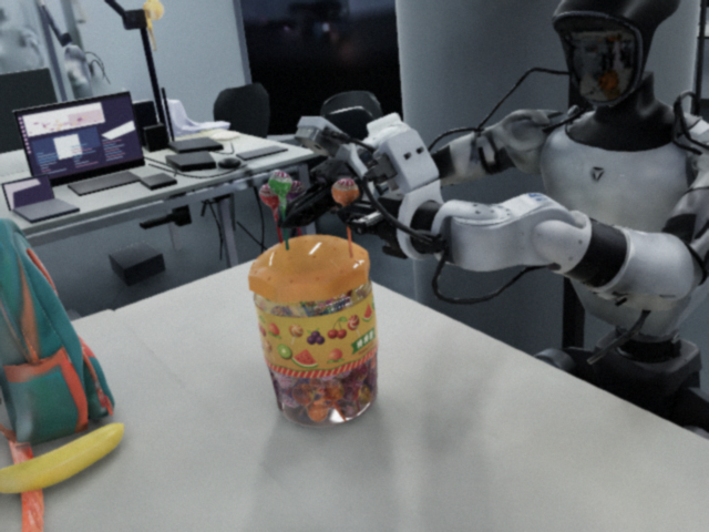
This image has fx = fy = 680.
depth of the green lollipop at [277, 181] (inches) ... 30.1
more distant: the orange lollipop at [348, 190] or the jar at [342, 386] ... jar
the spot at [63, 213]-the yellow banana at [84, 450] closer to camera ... yellow banana at [84, 450]
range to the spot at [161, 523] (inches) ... 28.7
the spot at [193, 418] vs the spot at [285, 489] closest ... spot at [285, 489]
